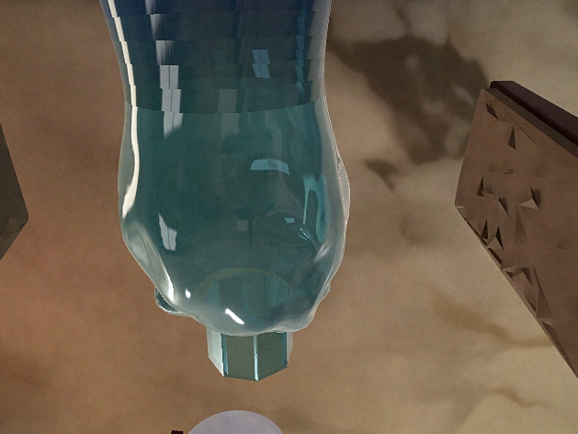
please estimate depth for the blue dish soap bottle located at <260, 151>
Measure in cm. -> Approximately 8.4cm.
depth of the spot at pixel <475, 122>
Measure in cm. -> Approximately 7.5cm.
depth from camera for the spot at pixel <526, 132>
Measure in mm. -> Approximately 62mm.
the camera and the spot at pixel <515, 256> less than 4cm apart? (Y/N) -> N.
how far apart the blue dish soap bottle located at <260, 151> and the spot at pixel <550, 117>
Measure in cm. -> Approximately 4.6cm.
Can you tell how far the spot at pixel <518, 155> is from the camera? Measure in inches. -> Approximately 2.5in.
